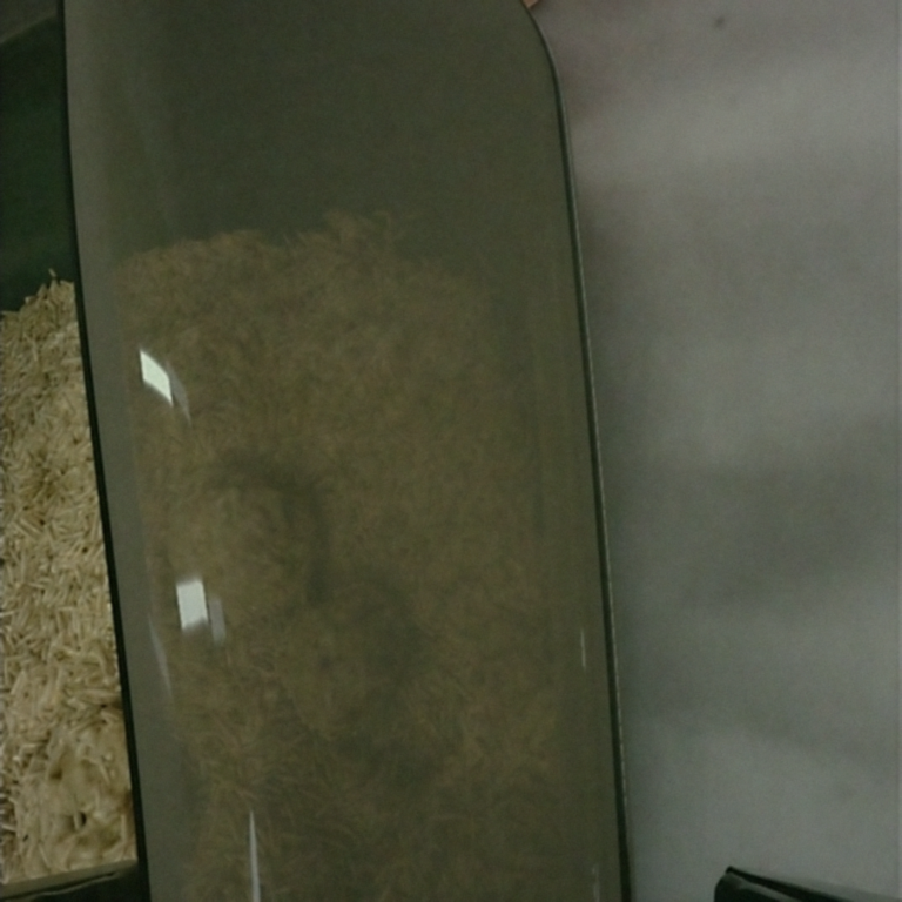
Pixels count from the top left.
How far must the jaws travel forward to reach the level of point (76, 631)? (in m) around 0.087 m
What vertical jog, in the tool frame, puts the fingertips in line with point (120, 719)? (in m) 0.038 m down
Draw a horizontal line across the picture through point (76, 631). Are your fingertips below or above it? below
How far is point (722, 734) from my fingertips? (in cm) around 7.0 cm
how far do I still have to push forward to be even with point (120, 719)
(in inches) around 2.8 in
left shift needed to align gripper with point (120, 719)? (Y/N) Y
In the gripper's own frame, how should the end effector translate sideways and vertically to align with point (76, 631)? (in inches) 3.9 in to the left, 0.9 in down
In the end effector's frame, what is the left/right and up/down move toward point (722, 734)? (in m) 0.052 m to the right, 0.019 m down
